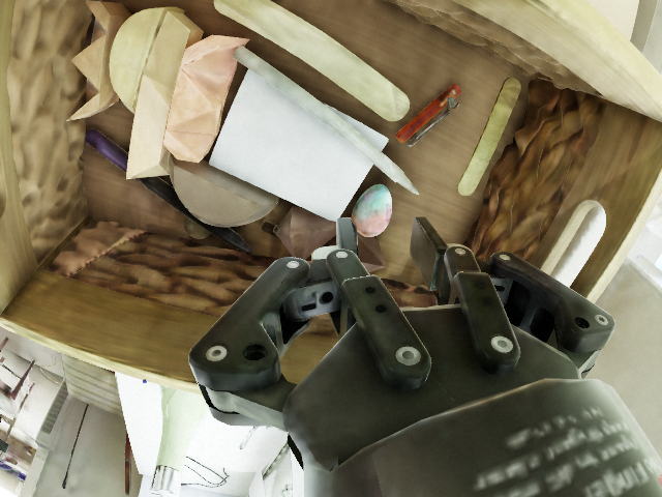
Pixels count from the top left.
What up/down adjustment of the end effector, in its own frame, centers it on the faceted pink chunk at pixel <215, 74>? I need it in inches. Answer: up by 3.3 inches
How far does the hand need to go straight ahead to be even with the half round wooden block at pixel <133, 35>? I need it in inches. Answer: 0.4 inches
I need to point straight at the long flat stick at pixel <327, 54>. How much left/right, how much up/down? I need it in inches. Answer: left by 1.0 inches, up by 3.6 inches
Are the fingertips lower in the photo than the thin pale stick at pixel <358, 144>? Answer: yes
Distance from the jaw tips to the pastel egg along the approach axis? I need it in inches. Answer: 1.2 inches
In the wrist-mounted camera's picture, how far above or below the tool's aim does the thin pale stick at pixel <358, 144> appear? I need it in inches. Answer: up by 1.7 inches
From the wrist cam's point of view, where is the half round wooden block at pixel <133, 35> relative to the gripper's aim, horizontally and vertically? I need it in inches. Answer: left by 4.9 inches, up by 4.4 inches
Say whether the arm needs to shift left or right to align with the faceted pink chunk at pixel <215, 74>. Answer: left
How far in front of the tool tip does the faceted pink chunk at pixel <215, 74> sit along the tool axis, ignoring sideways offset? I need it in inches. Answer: 1.0 inches
